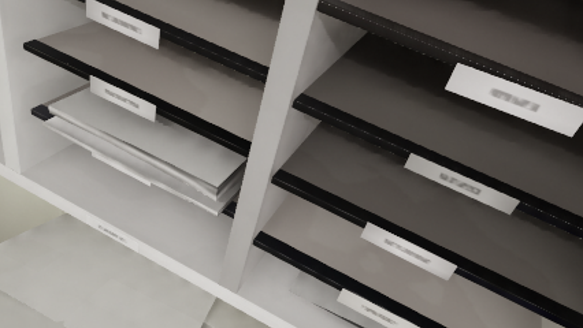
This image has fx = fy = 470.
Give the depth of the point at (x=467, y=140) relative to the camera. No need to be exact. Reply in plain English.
The point at (x=467, y=140) lies at roughly 31 cm from the camera.
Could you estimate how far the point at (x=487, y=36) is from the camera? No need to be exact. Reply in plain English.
Looking through the camera, the point at (x=487, y=36) is about 28 cm away.
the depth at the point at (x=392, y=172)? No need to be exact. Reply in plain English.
Looking through the camera, the point at (x=392, y=172) is about 38 cm away.
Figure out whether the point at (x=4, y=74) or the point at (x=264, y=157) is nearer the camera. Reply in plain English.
Checking the point at (x=264, y=157) against the point at (x=4, y=74), the one with less depth is the point at (x=264, y=157).
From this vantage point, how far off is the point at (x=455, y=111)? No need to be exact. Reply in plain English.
The point at (x=455, y=111) lies at roughly 34 cm from the camera.
